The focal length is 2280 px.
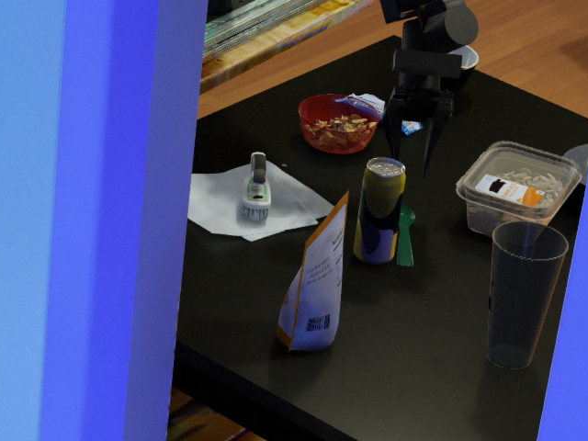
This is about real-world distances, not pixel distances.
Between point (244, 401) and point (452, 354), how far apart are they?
273mm

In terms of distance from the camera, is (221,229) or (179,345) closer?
(179,345)

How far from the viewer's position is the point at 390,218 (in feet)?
9.972

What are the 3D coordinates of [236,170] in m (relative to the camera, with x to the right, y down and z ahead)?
(-0.082, -0.072, 3.266)

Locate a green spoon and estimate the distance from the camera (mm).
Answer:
(403, 239), 3132 mm

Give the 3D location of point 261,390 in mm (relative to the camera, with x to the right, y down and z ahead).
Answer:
(-40, 208, 2797)

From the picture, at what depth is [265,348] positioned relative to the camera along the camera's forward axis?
113.06 inches

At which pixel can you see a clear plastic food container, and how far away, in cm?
(504, 168), 322.3 cm

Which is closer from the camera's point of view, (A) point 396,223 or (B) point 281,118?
(A) point 396,223

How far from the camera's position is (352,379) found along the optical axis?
283.1 cm

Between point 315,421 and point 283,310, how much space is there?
175 mm

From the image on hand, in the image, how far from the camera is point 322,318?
284.3 centimetres

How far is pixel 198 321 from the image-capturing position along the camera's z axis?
2911 millimetres

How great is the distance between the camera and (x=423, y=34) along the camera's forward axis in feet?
10.302

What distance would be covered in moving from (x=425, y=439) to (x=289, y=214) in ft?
1.752

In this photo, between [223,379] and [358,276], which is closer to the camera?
[223,379]

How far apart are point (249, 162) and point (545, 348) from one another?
0.582 metres

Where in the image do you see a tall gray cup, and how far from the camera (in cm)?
[537,265], 279.7 cm

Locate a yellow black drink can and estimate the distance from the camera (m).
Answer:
[374,211], 3.032 m

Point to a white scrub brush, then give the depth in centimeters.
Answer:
[256,175], 312.6 centimeters

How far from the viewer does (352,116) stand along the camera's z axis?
132.02 inches

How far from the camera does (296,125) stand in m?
3.415
